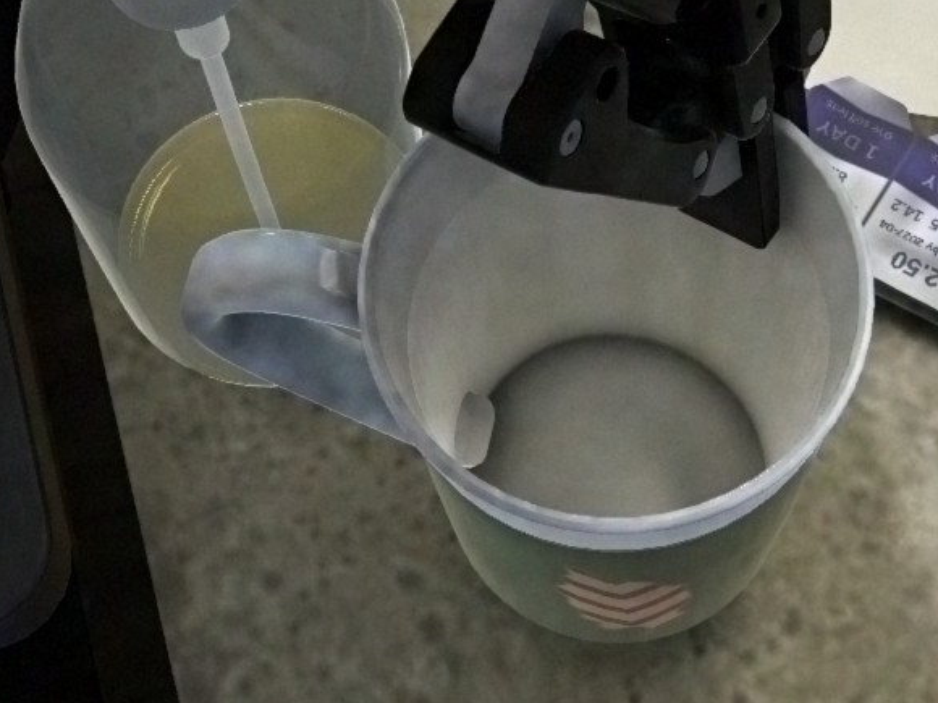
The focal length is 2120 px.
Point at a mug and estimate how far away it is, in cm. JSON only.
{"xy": [684, 351], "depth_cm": 48.0}
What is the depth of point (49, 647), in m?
1.260
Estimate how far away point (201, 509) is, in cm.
50.0
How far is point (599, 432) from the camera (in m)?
0.476
